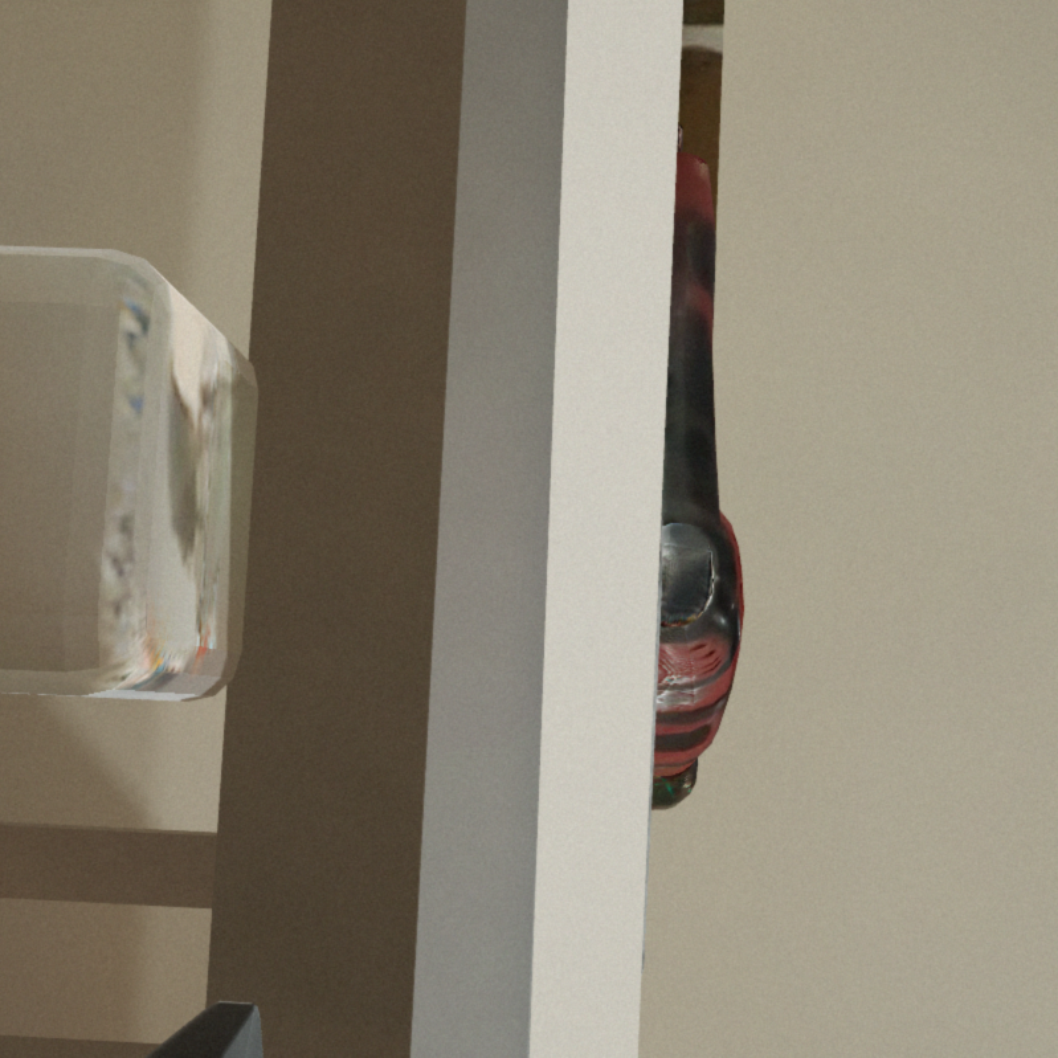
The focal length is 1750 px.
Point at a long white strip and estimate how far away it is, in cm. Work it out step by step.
Position in the image: (603, 207)
Opposite edges: (549, 526), (660, 530)
Apparent span = √((660 - 549)² + (530 - 526)²) = 111 px
True span ≈ 1.6 cm
Depth = focal length × true span / apparent span = 1750 × 1.6 / 111 = 25.2 cm
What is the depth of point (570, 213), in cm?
25.5
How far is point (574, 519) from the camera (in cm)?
25.9
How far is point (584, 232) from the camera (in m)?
0.255
